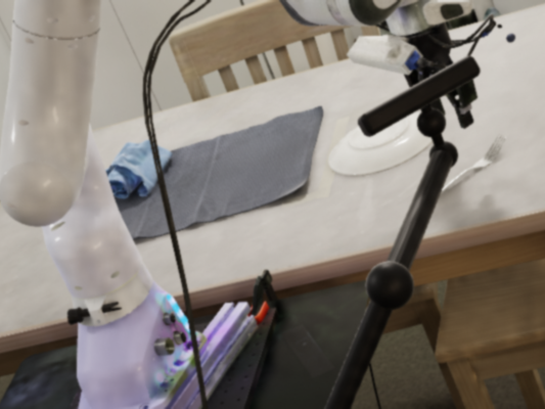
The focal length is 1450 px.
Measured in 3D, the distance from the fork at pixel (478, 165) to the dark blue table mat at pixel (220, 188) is 1.7 ft.
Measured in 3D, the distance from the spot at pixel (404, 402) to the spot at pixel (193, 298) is 3.2 ft.
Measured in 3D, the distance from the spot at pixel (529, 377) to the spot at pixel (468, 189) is 2.6 ft.
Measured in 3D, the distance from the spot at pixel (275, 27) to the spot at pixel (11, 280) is 2.6 ft.
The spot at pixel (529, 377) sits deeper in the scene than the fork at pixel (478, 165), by 2.0 ft.
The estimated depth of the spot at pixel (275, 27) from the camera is 9.7 ft.
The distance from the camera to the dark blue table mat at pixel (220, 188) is 8.4 ft.
